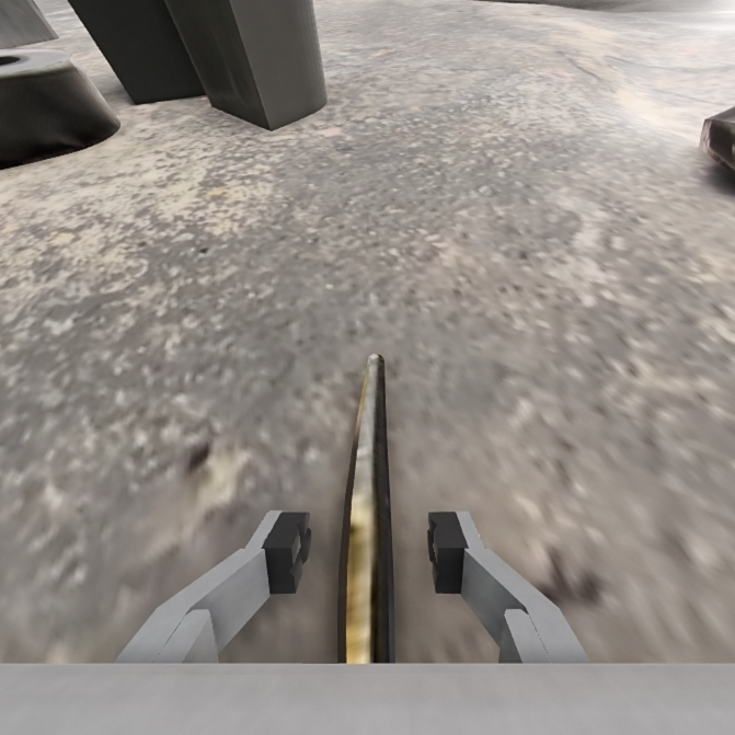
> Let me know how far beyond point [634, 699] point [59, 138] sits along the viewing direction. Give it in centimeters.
Around 30.0 cm.
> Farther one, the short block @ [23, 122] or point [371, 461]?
The short block @ [23, 122].
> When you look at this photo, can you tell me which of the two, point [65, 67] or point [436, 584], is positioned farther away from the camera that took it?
Point [65, 67].
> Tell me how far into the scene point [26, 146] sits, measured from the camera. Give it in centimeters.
Around 32.7 cm.
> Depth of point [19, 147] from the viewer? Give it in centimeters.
Around 32.5 cm.
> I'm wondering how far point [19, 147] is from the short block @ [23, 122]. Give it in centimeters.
Around 2.7 cm.
